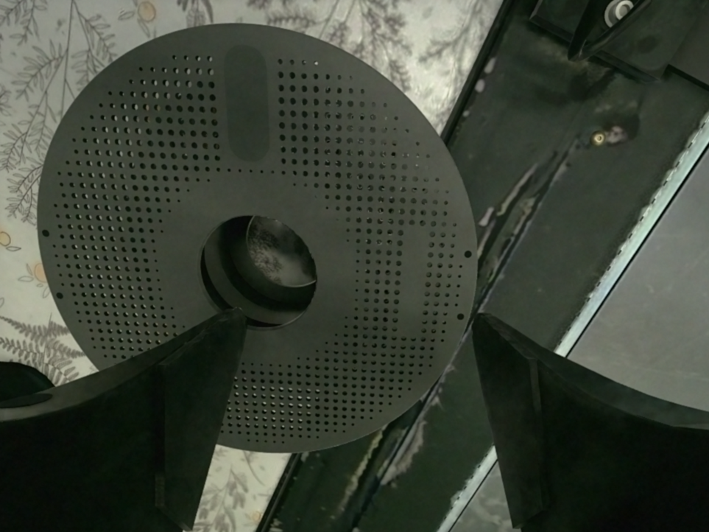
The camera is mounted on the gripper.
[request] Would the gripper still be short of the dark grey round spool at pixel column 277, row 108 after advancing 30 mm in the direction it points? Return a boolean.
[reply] True
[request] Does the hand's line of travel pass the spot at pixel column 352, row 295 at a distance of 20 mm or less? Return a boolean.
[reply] False
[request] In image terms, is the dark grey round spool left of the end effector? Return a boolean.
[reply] True
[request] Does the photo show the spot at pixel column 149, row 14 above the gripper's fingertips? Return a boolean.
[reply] True
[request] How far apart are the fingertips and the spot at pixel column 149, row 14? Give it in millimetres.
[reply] 200 mm
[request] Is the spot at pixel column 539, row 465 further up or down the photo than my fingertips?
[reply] Down
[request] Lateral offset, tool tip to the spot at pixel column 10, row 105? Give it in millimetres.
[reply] Left 202 mm
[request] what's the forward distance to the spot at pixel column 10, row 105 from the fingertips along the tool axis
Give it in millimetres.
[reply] 139 mm
